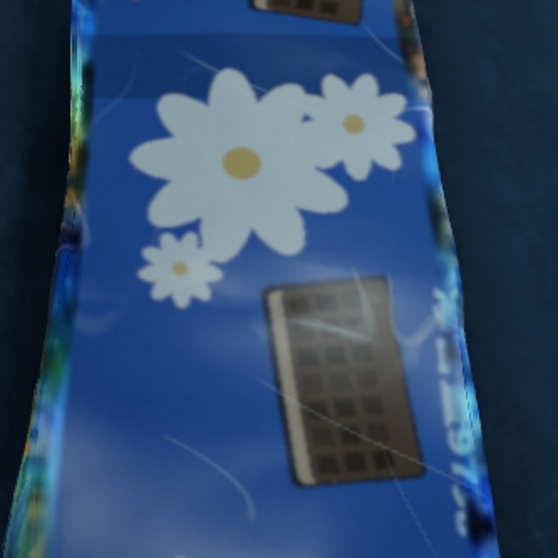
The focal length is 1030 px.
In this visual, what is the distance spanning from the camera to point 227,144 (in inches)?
5.29

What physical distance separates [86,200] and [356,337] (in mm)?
38

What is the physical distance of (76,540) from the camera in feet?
0.36

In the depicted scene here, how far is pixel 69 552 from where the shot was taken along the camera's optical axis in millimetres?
108

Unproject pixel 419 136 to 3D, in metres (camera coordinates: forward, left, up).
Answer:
(0.138, -0.019, 0.019)

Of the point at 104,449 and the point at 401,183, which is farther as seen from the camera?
the point at 401,183

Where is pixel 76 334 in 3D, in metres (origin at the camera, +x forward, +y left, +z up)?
(0.119, 0.024, -0.006)

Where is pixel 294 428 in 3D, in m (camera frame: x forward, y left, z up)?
(0.120, -0.002, -0.017)

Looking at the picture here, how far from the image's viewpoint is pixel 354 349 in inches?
4.95

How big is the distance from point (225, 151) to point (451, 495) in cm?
5.1

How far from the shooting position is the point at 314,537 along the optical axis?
114 millimetres

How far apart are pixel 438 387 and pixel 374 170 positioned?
3.0 cm

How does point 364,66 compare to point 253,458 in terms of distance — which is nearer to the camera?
point 253,458

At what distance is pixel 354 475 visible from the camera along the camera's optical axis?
0.389 ft

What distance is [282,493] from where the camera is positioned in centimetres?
11.6

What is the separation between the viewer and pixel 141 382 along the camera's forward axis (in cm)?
11.8

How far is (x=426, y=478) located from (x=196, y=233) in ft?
0.13

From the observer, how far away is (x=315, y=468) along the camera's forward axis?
0.388 ft

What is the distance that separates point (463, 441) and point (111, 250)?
0.157 feet
